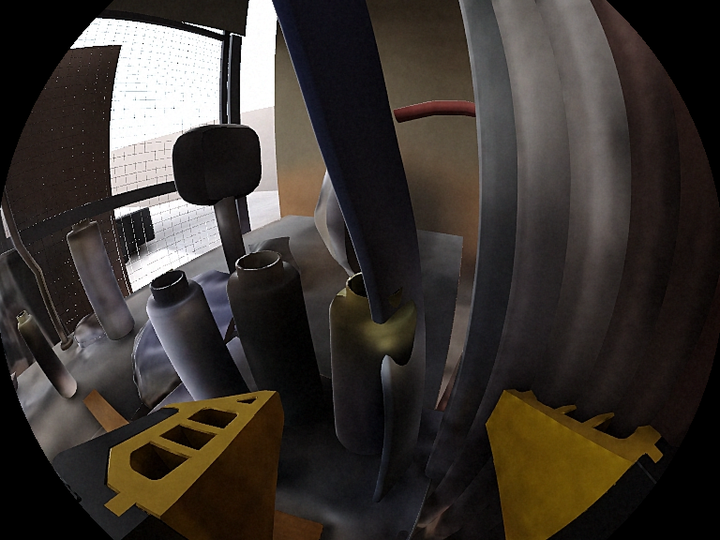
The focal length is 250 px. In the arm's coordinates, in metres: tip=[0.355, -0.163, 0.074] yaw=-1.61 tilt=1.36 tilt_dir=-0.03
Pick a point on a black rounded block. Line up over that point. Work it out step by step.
Black rounded block: at (217, 163)
Spot straight below the gripper: (375, 477)
Offset right in the picture ~ -0.162 m
Offset up in the picture ~ 0.204 m
Picture right, in the arm's axes = (cos(yaw), sin(yaw)) = (cos(-1.61), sin(-1.61)) = (-0.039, -0.999)
Picture up, in the arm's axes = (-sin(yaw), cos(yaw)) = (0.999, -0.039)
Move = offset right * picture right + offset up * picture up = -0.162 * (-0.039, -0.999) + 0.204 * (0.999, -0.039) = (0.210, 0.154) m
Goal = tip + move = (0.355, -0.163) + (0.210, 0.154) = (0.565, -0.009) m
Distance to move = sqrt(0.210**2 + 0.154**2) = 0.260 m
Already lined up (within 0.02 m)? 0.260 >= 0.02, so no
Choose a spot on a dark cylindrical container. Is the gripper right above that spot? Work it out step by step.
Dark cylindrical container: at (283, 364)
Spot straight below the gripper: (375, 477)
Offset right in the picture ~ -0.050 m
Offset up in the picture ~ 0.039 m
Picture right, in the arm's axes = (cos(yaw), sin(yaw)) = (cos(-1.61), sin(-1.61)) = (-0.039, -0.999)
Picture up, in the arm's axes = (-sin(yaw), cos(yaw)) = (0.999, -0.039)
Move = offset right * picture right + offset up * picture up = -0.050 * (-0.039, -0.999) + 0.039 * (0.999, -0.039) = (0.041, 0.048) m
Goal = tip + move = (0.355, -0.163) + (0.041, 0.048) = (0.396, -0.115) m
Distance to move = sqrt(0.041**2 + 0.048**2) = 0.063 m
Lined up (within 0.02 m)? 0.063 >= 0.02, so no
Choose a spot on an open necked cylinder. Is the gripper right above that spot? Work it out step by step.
Open necked cylinder: at (172, 309)
Spot straight below the gripper: (375, 477)
Offset right in the picture ~ -0.095 m
Offset up in the picture ~ 0.027 m
Picture right, in the arm's axes = (cos(yaw), sin(yaw)) = (cos(-1.61), sin(-1.61)) = (-0.039, -0.999)
Picture up, in the arm's axes = (-sin(yaw), cos(yaw)) = (0.999, -0.039)
Move = offset right * picture right + offset up * picture up = -0.095 * (-0.039, -0.999) + 0.027 * (0.999, -0.039) = (0.031, 0.094) m
Goal = tip + move = (0.355, -0.163) + (0.031, 0.094) = (0.386, -0.069) m
Distance to move = sqrt(0.031**2 + 0.094**2) = 0.099 m
Lined up (within 0.02 m)? 0.099 >= 0.02, so no
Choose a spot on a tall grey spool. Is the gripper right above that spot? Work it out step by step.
Tall grey spool: at (93, 271)
Spot straight below the gripper: (375, 477)
Offset right in the picture ~ -0.353 m
Offset up in the picture ~ 0.122 m
Picture right, in the arm's axes = (cos(yaw), sin(yaw)) = (cos(-1.61), sin(-1.61)) = (-0.039, -0.999)
Picture up, in the arm's axes = (-sin(yaw), cos(yaw)) = (0.999, -0.039)
Move = offset right * picture right + offset up * picture up = -0.353 * (-0.039, -0.999) + 0.122 * (0.999, -0.039) = (0.136, 0.348) m
Goal = tip + move = (0.355, -0.163) + (0.136, 0.348) = (0.491, 0.185) m
Distance to move = sqrt(0.136**2 + 0.348**2) = 0.374 m
Lined up (within 0.02 m)? 0.374 >= 0.02, so no
